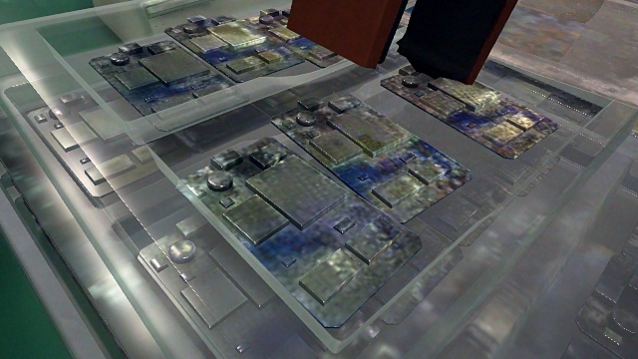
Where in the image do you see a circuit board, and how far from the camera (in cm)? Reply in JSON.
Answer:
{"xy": [364, 138], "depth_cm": 13.2}

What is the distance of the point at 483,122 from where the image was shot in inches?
5.84

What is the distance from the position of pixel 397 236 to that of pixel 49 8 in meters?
0.41

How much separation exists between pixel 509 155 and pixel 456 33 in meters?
0.04

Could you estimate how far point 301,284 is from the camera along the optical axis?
91 millimetres

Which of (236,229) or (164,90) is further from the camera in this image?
(164,90)

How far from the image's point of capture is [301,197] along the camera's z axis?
11.0cm

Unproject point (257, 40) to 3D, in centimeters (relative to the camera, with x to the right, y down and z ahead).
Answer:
(-2.7, -6.1, 18.2)

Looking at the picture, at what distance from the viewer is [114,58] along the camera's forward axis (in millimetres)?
158

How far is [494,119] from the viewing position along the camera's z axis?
0.493 ft

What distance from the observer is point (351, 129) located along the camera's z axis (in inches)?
5.33

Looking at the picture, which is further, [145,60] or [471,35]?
[145,60]

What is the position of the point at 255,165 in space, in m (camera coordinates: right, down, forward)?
(-0.019, -0.004, 0.121)

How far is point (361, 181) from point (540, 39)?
0.12 metres

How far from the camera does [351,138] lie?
0.13m

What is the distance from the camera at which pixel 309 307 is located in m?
0.09

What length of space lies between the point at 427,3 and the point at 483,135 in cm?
4.7

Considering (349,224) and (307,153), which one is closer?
(349,224)
